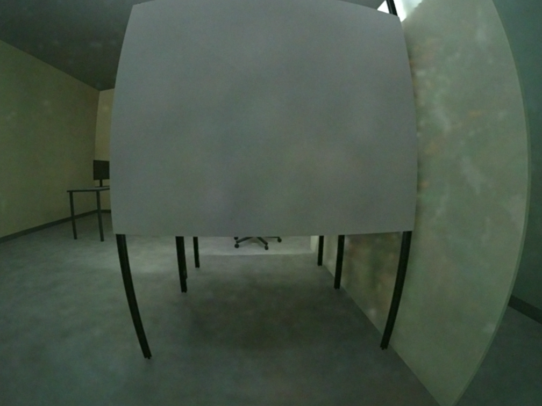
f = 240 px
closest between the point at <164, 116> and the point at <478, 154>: the point at <478, 154>
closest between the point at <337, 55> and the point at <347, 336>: the point at <337, 55>
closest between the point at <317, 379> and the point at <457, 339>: the point at <457, 339>
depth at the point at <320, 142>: 0.827 m
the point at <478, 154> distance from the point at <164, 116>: 1.104 m
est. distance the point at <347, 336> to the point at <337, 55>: 1.399 m
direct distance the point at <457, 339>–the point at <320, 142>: 0.917 m
